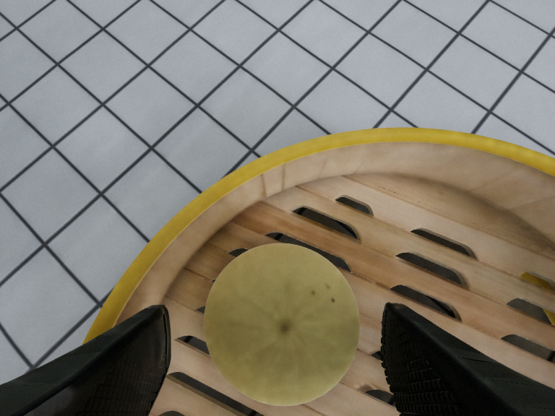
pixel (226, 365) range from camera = 8.8 centimetres.
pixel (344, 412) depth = 11.1 centimetres.
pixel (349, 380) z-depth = 11.4 centimetres.
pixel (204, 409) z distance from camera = 11.2 centimetres.
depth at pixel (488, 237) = 12.8 centimetres.
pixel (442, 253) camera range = 12.6 centimetres.
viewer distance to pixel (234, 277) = 9.4 centimetres.
